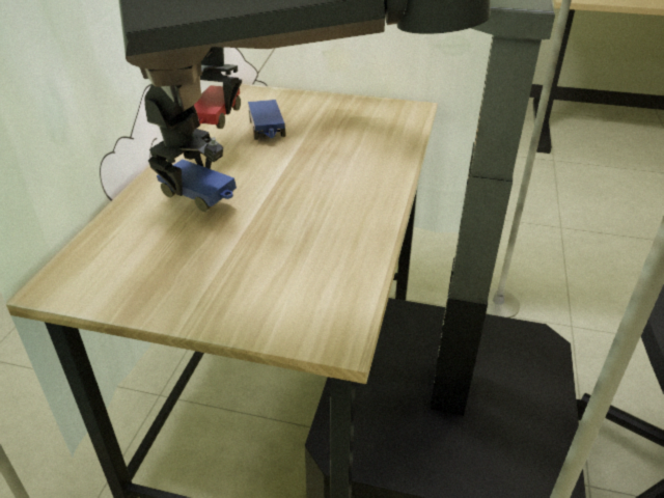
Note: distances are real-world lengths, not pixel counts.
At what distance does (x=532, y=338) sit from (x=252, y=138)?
0.913 m

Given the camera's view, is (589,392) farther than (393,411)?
Yes

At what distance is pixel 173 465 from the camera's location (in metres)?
1.562

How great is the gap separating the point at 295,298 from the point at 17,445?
110.8 centimetres

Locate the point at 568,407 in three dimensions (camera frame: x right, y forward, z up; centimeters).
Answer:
(56.7, 142.5, -38.0)

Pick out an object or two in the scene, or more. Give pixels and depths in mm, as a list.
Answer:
- blue toy carriage (195, 185): 1145 mm

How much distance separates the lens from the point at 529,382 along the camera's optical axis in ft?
4.875

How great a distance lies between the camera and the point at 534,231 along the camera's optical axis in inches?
95.54

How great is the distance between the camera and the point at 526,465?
1.298 metres

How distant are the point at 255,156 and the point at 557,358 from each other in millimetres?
933

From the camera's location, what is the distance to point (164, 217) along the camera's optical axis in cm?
117.2

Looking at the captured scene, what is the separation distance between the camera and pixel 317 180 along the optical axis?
1291 mm

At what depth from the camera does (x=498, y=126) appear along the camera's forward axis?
977 mm

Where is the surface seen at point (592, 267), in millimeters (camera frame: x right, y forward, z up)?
(986, 2241, -69)

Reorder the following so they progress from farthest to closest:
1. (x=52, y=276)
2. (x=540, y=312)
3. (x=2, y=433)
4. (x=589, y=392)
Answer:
1. (x=540, y=312)
2. (x=589, y=392)
3. (x=2, y=433)
4. (x=52, y=276)

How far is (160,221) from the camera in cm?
116.0

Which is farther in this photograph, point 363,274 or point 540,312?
point 540,312

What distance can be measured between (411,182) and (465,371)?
437 mm
